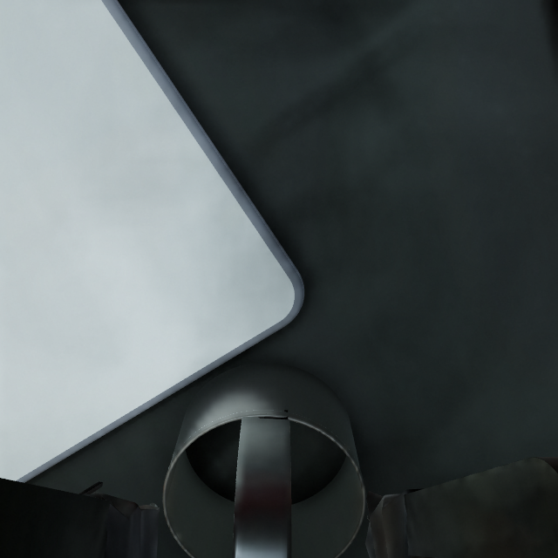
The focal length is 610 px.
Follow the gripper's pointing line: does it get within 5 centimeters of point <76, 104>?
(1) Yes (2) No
(2) No
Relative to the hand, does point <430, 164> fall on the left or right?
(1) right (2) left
(1) right
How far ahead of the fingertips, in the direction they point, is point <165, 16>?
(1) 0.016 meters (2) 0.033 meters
(2) 0.033 meters
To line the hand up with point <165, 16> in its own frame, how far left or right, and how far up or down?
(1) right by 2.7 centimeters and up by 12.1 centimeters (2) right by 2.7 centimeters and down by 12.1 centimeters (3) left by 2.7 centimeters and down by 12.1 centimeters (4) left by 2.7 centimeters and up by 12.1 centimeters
(4) left by 2.7 centimeters and up by 12.1 centimeters
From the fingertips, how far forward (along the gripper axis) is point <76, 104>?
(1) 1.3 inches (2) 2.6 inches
(1) 1.3 inches
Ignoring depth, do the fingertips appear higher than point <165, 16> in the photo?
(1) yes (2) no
(2) no
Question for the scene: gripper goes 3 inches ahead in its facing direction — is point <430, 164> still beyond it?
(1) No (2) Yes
(1) No
